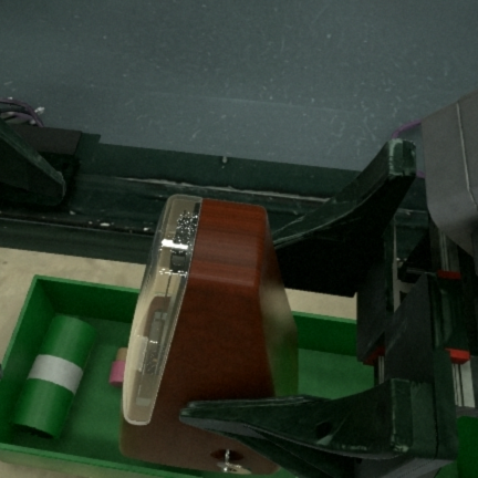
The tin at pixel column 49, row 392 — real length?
10.0 centimeters
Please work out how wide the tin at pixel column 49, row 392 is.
4.0 centimeters
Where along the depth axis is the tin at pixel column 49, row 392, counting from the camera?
41.5 centimeters
